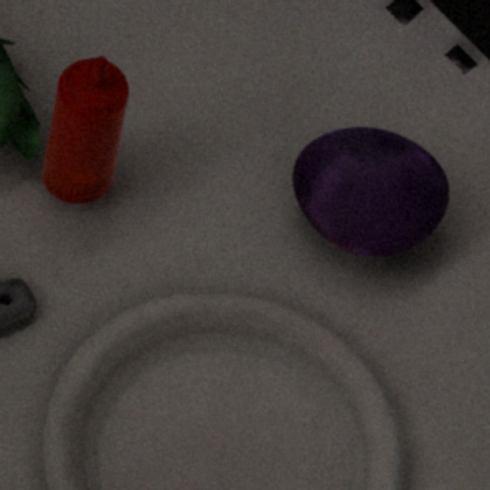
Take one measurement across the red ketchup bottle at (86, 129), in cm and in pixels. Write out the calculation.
Actual size ≈ 3.5 cm
Edge pixels: (51, 123), (120, 136)
Apparent size = √((120 - 51)² + (136 - 123)²) = 70 px
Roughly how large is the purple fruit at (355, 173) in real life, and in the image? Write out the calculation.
Actual size ≈ 7.6 cm
Edge pixels: (318, 136), (423, 242)
Apparent size = √((423 - 318)² + (242 - 136)²) = 149 px
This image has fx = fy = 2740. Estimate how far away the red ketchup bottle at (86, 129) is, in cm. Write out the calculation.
Depth = focal length × actual size / apparent size = 2740 × 3.5 / 70 = 137.0 cm
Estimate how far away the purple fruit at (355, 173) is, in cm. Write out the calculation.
Depth = focal length × actual size / apparent size = 2740 × 7.6 / 149 = 139.8 cm
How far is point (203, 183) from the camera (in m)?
1.433
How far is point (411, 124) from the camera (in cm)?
147.2
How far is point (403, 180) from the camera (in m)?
1.384
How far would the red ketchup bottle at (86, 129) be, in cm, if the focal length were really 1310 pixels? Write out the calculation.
Depth = focal length × actual size / apparent size = 1310 × 3.5 / 70 = 65.5 cm
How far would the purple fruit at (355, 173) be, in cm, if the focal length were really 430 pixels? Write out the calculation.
Depth = focal length × actual size / apparent size = 430 × 7.6 / 149 = 21.9 cm
